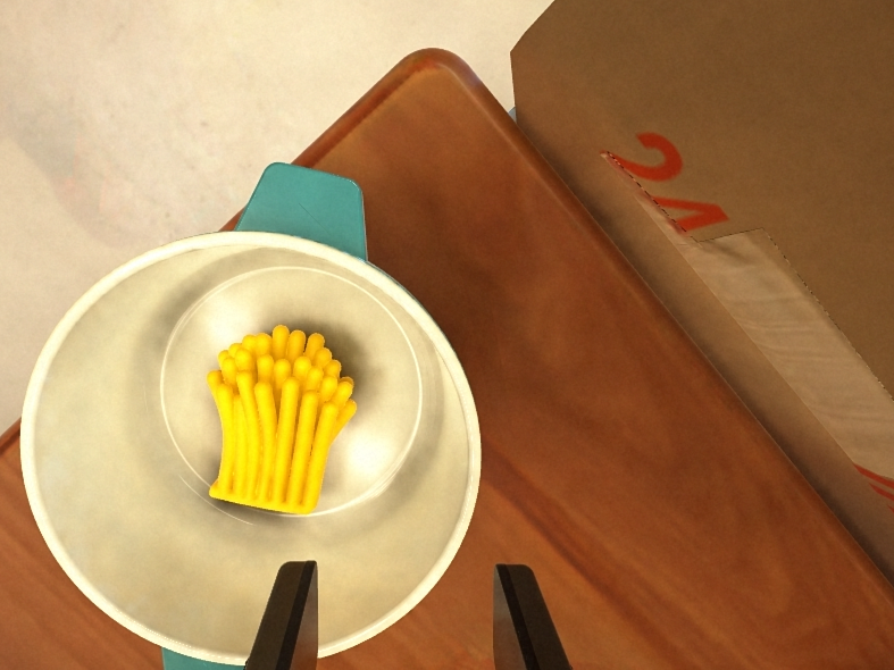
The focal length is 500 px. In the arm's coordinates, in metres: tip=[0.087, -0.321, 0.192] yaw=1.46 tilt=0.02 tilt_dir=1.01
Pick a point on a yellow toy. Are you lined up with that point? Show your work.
Yellow toy: pixel (275, 401)
Spot straight below the gripper: (397, 420)
Gap right in the image ≈ -0.042 m
Gap up in the image ≈ 0.014 m
Image right, in the arm's axes = (cos(yaw), sin(yaw)) = (cos(1.46), sin(1.46)) = (0.111, 0.994)
Image up, in the arm's axes = (-sin(yaw), cos(yaw)) = (-0.994, 0.111)
Move = gap right × image right + gap up × image up = -0.042 × (0.111, 0.994) + 0.014 × (-0.994, 0.111) = (-0.019, -0.040) m
Target = tip + move = (0.087, -0.321) + (-0.019, -0.040) = (0.068, -0.361) m
Length of the move = √((-0.019)² + (-0.040)²) = 0.044 m
Lined up (within 0.02 m)? 0.044 ≥ 0.02, so no
